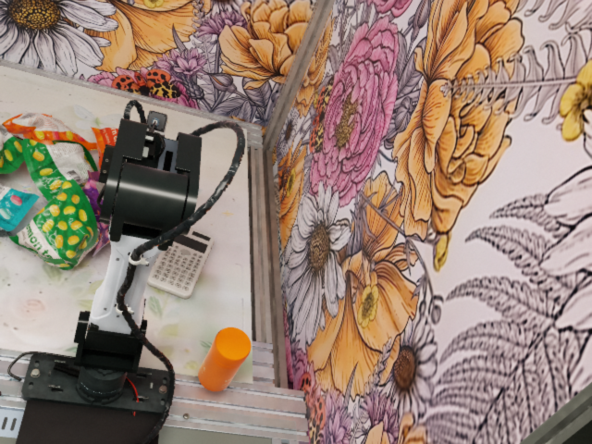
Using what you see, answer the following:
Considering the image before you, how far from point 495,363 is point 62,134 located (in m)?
0.92

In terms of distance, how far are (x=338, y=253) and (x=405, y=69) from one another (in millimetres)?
302

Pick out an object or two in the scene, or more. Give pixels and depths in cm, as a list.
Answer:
- orange jar [219,378]: 92.5 cm

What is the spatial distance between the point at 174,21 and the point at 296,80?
30.2 centimetres

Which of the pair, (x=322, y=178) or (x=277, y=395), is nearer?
(x=277, y=395)

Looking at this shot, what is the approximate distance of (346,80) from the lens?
44.98 inches

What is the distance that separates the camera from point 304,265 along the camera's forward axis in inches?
45.15

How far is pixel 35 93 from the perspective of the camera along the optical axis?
4.335 feet

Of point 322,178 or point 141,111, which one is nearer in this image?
point 141,111

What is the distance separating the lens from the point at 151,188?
626mm

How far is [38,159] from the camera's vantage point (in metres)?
1.08

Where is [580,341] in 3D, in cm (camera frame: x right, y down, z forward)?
(21.9, 9.2, 48.2)

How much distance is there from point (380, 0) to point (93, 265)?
0.66 m

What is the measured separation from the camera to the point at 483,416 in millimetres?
574

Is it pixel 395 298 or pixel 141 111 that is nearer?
pixel 395 298

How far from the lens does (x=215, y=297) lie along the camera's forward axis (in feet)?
3.58

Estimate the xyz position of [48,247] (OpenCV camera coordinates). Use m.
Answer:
(-0.391, 0.040, 0.986)

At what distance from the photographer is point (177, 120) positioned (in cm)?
143.1
